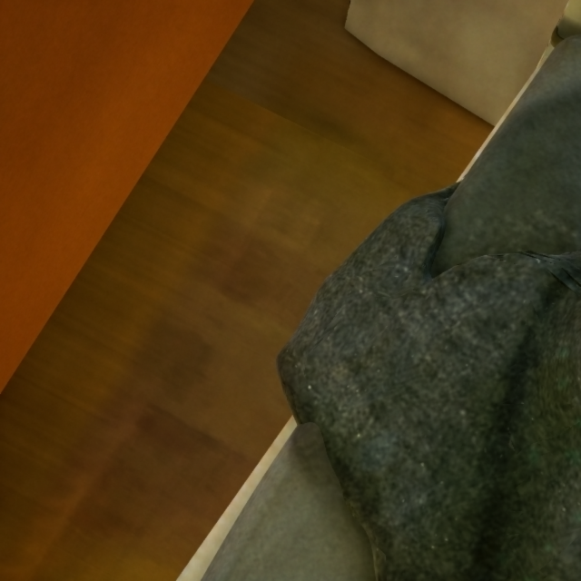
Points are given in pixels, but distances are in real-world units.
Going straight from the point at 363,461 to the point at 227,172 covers 59cm.
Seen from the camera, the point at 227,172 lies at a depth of 112cm.
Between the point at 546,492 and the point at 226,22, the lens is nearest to the point at 546,492.
